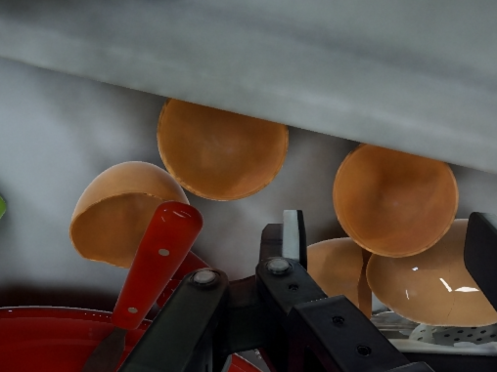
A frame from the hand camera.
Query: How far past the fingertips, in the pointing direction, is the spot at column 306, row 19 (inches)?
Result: 0.4 in
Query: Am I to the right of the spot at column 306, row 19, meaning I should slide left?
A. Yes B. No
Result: A
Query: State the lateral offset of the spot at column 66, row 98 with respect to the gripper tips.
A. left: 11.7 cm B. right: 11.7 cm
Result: A
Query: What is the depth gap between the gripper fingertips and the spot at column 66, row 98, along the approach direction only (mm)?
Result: 13 mm
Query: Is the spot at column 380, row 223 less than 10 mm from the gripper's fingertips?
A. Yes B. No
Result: B
